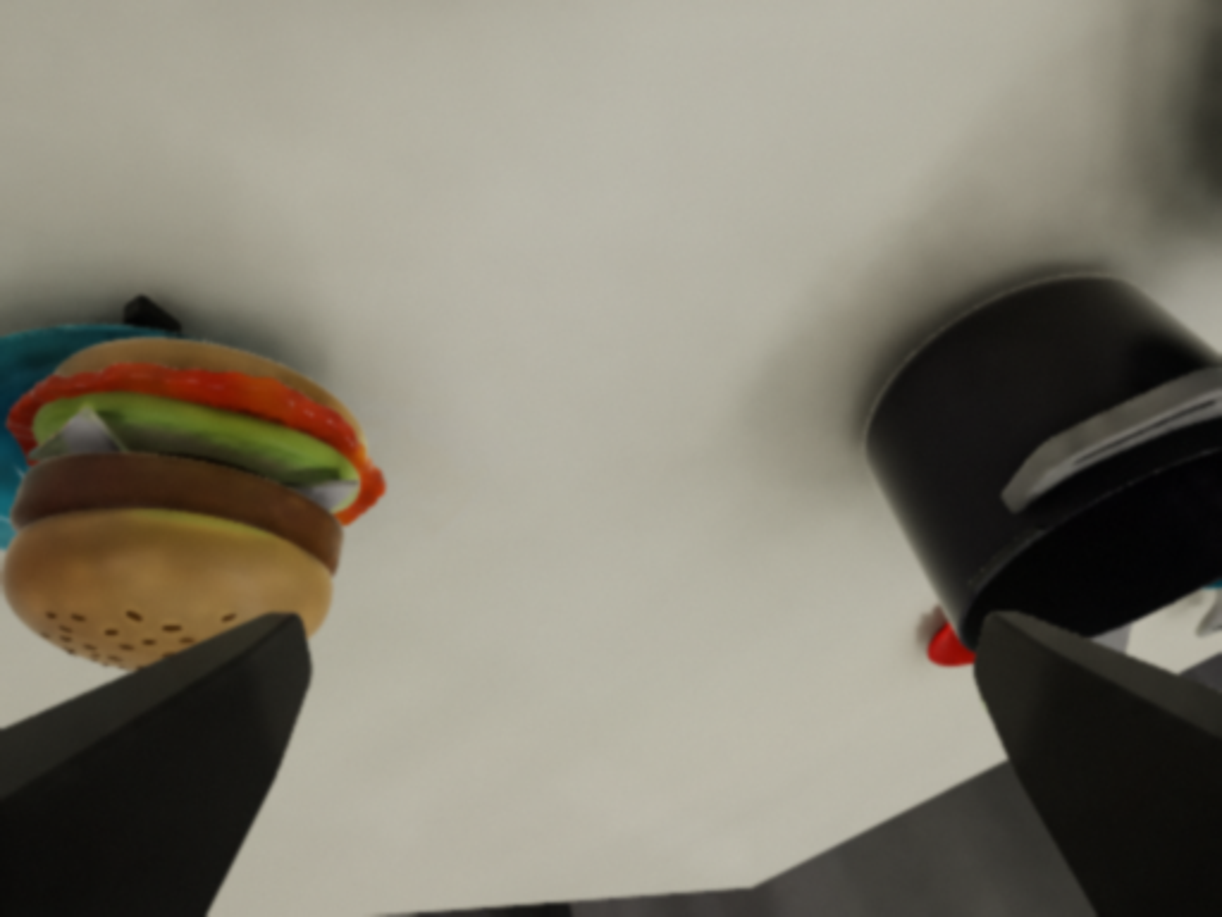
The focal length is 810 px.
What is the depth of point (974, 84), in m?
0.203
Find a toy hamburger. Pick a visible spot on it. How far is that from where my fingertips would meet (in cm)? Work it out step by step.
Where the fingertips would meet: pixel (643, 634), depth: about 10.5 cm
Toy hamburger: pixel (208, 519), depth: about 15.8 cm
Forward = object depth - fingertip depth = 15.8 - 10.5 = 5.3 cm
Right of the fingertips: about -8.3 cm
Down from the fingertips: about -1.1 cm
Total distance = sqrt(forward^2 + right^2 + down^2) = sqrt(5.3^2 + (-8.3)^2 + (-1.1)^2) = 9.9 cm
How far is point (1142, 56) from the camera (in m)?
0.208
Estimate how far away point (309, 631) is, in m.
0.183
